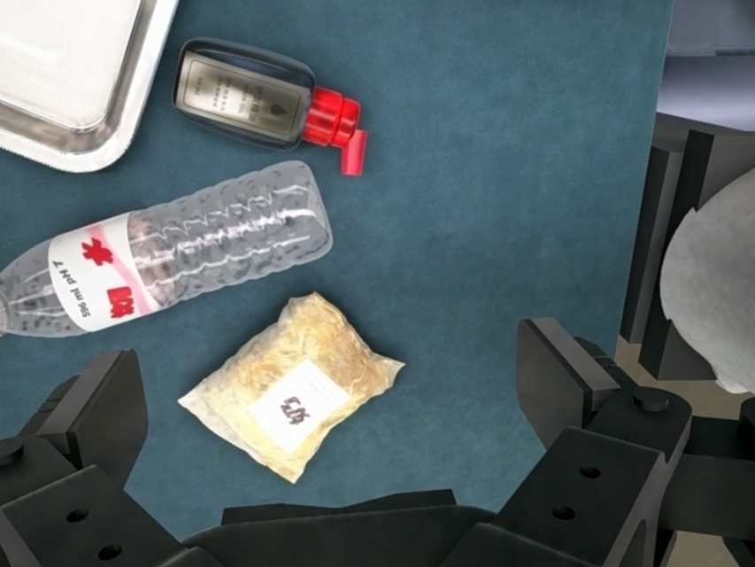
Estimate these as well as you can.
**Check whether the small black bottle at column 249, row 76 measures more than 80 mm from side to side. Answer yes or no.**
No.

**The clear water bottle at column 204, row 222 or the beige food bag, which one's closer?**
Looks like the clear water bottle.

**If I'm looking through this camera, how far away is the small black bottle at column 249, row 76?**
352 mm from the camera.

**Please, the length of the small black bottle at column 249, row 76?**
It comes to about 74 mm.

